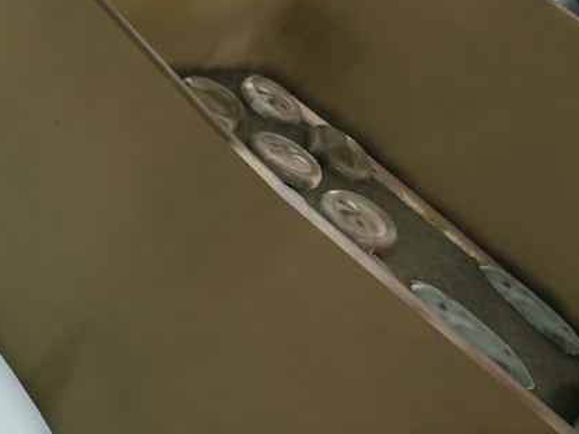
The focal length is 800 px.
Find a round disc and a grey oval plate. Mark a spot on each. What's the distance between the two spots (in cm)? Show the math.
Round disc: pixel (330, 151), depth: about 43.9 cm
Grey oval plate: pixel (560, 333), depth: about 39.6 cm
Difference in the image plane: about 13.9 cm
Depth difference = 43.9 - 39.6 = 4.3 cm
Total distance = sqrt(difference in the image plane^2 + depth difference^2) = sqrt(13.9^2 + 4.3^2) = 14.5 cm
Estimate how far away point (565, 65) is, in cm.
39.6
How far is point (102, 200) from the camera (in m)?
0.207
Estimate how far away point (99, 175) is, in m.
0.206
